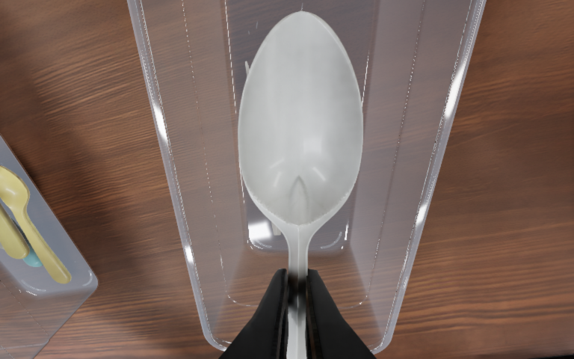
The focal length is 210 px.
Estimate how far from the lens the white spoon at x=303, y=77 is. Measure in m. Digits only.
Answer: 0.06
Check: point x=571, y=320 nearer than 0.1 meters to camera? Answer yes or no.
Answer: no
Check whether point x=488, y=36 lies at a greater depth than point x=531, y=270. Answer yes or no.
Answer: no
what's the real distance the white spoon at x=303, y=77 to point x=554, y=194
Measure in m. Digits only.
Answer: 0.30
